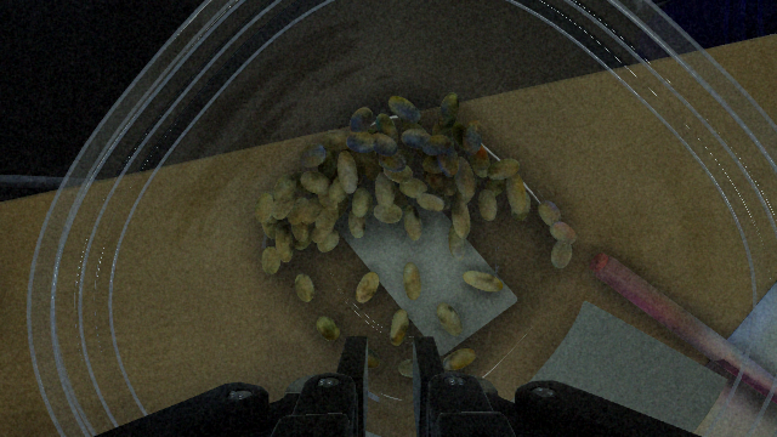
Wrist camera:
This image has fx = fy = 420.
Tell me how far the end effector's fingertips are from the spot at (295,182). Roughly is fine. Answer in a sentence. That's about 9 centimeters.
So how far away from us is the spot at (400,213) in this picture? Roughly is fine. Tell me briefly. Close to 19 centimeters.
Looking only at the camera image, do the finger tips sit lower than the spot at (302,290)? Yes.
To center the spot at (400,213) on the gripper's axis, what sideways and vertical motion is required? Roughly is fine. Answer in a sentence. 0 centimeters right and 5 centimeters up should do it.
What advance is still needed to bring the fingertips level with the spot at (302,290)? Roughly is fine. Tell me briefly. Estimated 7 centimeters.
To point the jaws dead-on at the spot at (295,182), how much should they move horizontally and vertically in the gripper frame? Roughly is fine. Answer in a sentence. To center the spot at (295,182) on the tool axis, the gripper moves 4 centimeters left and 6 centimeters up.
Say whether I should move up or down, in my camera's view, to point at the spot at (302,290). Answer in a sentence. That's a move up.
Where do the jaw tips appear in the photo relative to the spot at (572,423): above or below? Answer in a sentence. In the photo, the jaw tips are above the spot at (572,423).
